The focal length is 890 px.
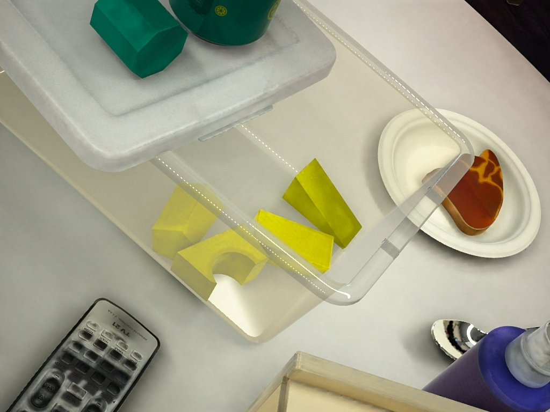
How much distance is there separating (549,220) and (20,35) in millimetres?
485

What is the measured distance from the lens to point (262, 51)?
0.56 metres

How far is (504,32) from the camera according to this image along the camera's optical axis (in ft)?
7.64

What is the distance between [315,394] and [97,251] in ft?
0.71

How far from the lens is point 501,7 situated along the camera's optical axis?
7.863 ft

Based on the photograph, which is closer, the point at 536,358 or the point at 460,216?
the point at 536,358

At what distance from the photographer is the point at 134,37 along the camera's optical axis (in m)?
0.48

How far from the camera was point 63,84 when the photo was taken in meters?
0.48

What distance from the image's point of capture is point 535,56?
2319 millimetres

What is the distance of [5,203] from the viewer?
0.58 meters

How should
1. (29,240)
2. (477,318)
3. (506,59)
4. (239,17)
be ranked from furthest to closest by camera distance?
(506,59)
(477,318)
(29,240)
(239,17)

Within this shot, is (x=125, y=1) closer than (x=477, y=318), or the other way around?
(x=125, y=1)

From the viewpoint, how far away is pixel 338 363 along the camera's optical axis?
428mm

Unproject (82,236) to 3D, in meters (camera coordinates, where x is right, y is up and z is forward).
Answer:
(-0.127, -0.020, 0.586)

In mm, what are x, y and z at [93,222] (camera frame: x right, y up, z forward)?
(-122, -11, 595)

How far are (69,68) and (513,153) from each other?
433 mm

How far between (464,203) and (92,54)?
34.8cm
